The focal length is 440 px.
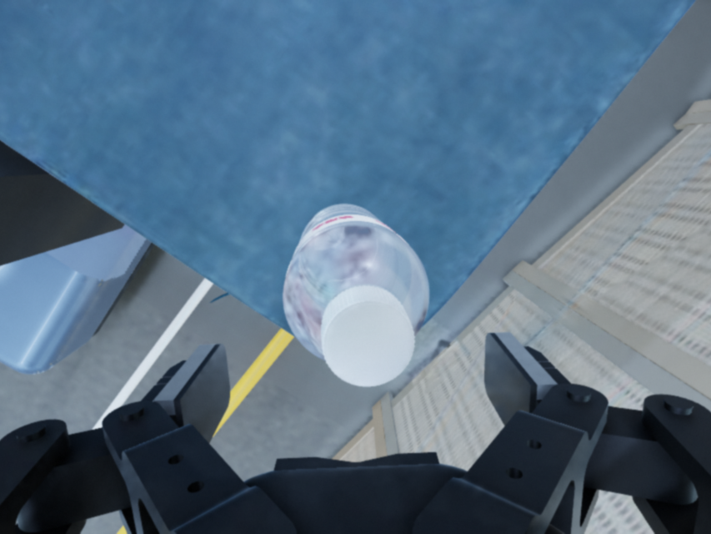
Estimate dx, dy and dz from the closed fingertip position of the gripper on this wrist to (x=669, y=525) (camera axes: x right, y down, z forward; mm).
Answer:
(62, 21, -64)

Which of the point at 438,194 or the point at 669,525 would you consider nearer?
the point at 669,525

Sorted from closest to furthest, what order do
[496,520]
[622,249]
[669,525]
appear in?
[496,520] → [669,525] → [622,249]

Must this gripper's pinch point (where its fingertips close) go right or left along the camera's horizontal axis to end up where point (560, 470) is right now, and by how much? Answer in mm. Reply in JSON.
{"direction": "right", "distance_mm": 32}

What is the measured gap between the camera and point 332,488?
0.248 feet

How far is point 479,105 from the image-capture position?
32.6 cm

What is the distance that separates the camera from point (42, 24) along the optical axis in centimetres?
31.1

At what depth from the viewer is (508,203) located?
344 mm

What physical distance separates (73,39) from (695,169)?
1.034m

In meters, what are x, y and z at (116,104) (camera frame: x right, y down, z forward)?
(-0.176, -0.119, 0.324)

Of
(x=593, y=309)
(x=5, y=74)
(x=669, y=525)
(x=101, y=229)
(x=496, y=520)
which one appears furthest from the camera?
(x=593, y=309)

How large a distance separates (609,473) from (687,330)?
0.667m

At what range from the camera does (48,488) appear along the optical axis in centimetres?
9.1

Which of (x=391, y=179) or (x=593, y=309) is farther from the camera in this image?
(x=593, y=309)

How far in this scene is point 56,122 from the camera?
1.072ft

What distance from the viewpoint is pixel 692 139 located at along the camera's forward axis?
94.8 centimetres

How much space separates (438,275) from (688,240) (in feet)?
2.066

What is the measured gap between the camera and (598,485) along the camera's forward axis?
0.315 ft

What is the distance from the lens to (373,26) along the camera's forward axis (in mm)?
313

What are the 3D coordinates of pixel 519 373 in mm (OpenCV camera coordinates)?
(43, 28, 113)

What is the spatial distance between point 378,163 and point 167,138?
0.160 metres

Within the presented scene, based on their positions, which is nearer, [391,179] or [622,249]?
[391,179]

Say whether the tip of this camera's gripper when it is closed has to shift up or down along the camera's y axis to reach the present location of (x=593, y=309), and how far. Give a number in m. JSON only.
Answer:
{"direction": "down", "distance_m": 0.047}

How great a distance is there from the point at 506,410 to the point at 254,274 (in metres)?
0.265

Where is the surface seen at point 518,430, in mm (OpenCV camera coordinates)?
(30, 30, 79)

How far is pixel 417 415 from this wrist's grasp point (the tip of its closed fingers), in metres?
0.926

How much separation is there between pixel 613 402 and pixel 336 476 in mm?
679
